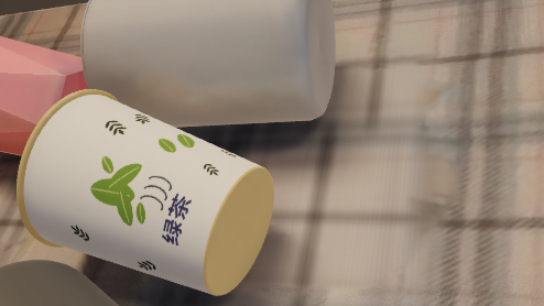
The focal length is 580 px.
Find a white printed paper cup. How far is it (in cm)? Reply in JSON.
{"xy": [108, 154], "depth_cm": 21.9}
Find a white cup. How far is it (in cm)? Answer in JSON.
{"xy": [225, 58], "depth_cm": 24.4}
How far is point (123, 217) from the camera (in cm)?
21.4
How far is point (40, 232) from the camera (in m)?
0.24
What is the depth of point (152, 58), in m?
0.26
